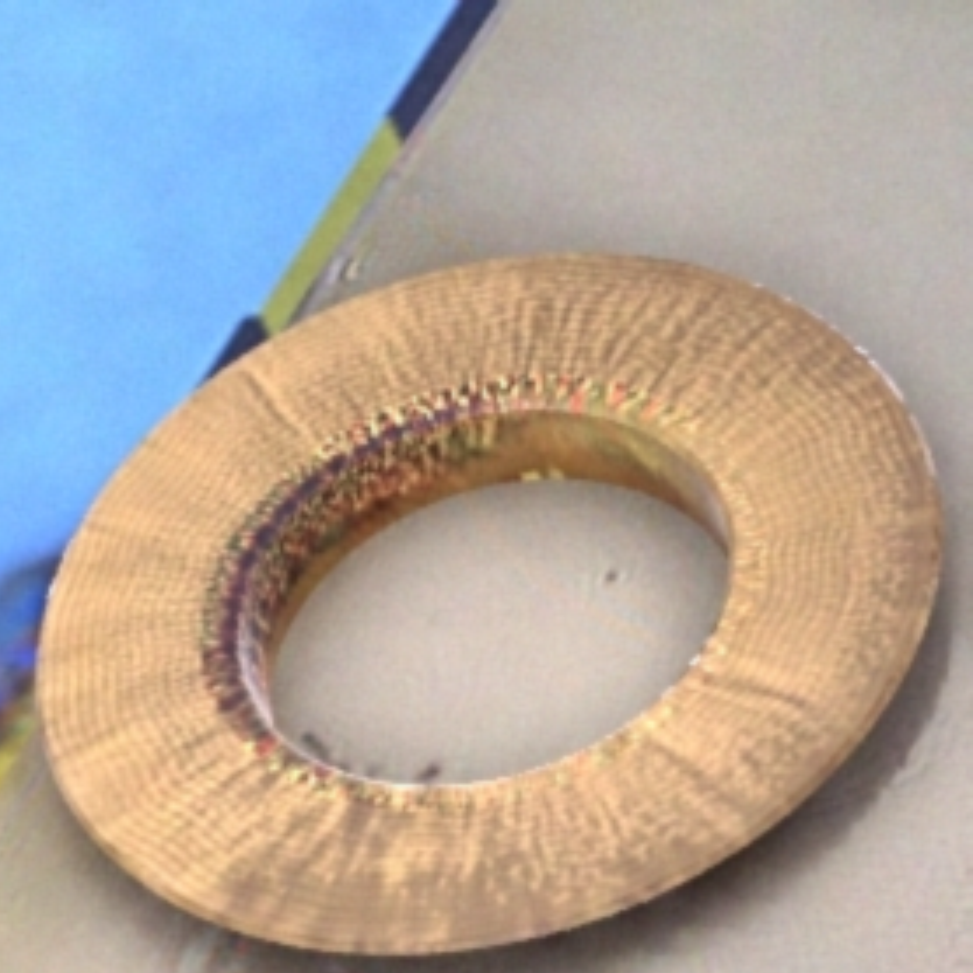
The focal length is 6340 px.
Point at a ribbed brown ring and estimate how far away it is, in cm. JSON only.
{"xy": [687, 789], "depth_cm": 88.2}
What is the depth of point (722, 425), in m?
0.927
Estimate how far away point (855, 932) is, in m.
0.879
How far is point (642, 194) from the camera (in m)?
0.986
